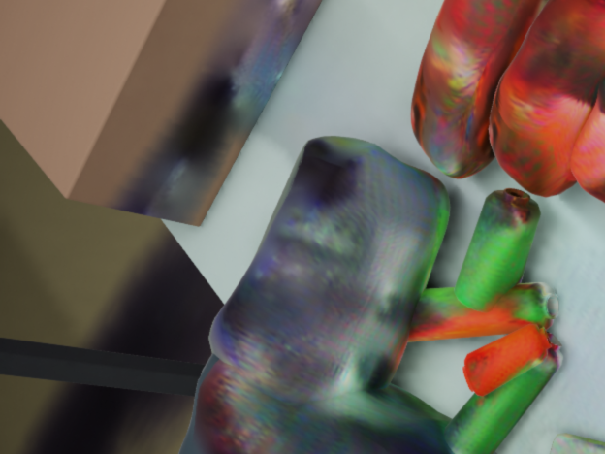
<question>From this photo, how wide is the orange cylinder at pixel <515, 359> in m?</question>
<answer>0.04 m</answer>
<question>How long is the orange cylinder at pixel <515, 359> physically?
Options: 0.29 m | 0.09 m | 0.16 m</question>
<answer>0.09 m</answer>
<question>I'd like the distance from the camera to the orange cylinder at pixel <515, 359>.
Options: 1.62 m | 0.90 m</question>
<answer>1.62 m</answer>
